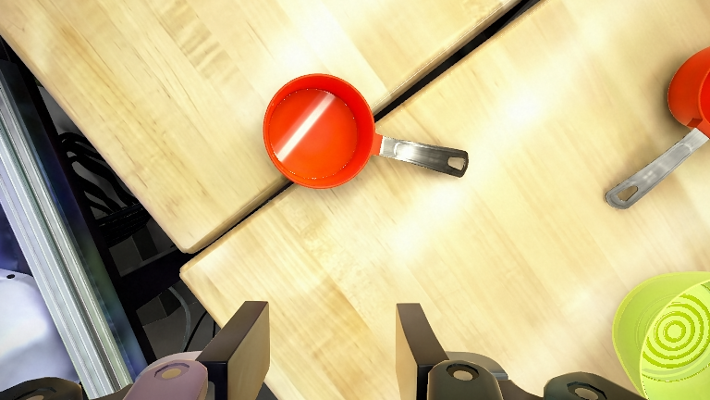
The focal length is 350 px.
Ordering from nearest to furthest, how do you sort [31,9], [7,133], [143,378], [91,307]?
[143,378], [31,9], [7,133], [91,307]

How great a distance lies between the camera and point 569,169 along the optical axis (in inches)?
10.69

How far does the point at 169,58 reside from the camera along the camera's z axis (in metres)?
0.263

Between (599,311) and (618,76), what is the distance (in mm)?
184

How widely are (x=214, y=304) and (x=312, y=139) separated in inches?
6.03

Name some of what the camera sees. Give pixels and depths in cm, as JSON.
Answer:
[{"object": "red measuring cup", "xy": [322, 113], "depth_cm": 25.7}]

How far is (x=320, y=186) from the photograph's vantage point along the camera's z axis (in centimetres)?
23.1

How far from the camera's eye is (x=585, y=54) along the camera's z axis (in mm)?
263

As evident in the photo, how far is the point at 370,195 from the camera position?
27.3cm

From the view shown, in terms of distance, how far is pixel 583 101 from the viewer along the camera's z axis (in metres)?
0.266

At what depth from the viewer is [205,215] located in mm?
275

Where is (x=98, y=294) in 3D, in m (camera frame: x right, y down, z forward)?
(-0.234, 0.086, 0.320)

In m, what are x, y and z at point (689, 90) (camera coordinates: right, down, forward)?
(0.229, -0.075, 0.240)

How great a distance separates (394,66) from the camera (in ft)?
0.867

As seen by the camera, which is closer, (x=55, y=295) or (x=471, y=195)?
(x=471, y=195)

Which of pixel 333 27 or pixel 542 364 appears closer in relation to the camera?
pixel 333 27

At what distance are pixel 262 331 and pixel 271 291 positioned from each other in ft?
0.626

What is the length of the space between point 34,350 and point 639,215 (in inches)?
19.50
